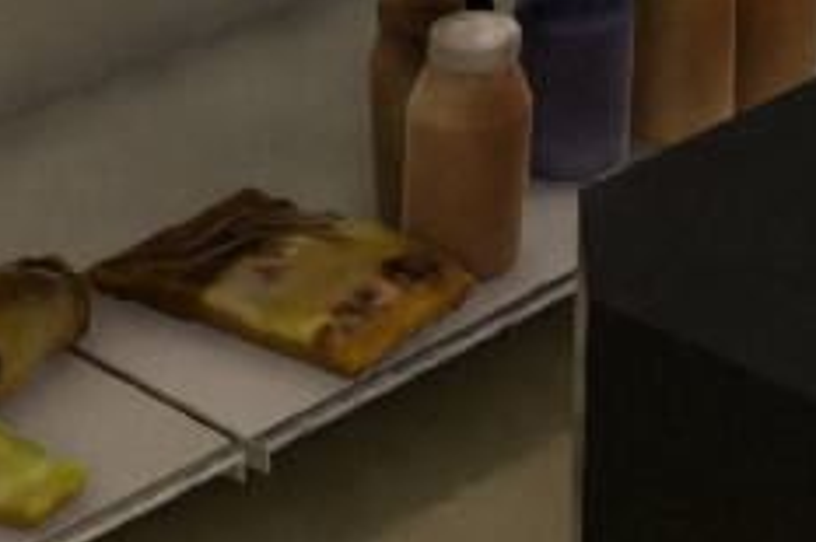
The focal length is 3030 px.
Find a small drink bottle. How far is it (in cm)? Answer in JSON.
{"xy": [474, 159], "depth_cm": 139.5}
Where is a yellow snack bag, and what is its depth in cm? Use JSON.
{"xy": [348, 284], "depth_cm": 139.4}
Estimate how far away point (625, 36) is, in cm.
149.0
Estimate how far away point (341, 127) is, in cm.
159.4
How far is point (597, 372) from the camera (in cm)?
109.9
